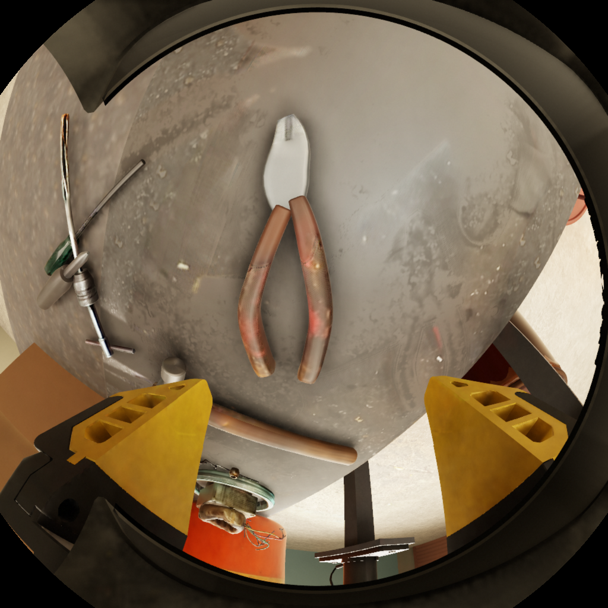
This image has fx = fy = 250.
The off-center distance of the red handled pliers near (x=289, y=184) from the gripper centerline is 1.6 cm to the left.
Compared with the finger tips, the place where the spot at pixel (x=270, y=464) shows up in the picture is lower.
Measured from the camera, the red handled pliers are 12.7 cm away.
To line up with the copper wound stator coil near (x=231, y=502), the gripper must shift left.
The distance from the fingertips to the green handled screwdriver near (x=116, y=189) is 19.0 cm.
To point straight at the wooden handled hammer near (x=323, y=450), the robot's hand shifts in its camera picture down.
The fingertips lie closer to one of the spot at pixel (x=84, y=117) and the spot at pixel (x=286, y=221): the spot at pixel (x=286, y=221).
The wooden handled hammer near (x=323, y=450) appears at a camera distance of 23.4 cm.
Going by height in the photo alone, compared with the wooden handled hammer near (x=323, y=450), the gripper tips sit higher.
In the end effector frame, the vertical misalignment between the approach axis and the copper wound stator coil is 32.8 cm down.
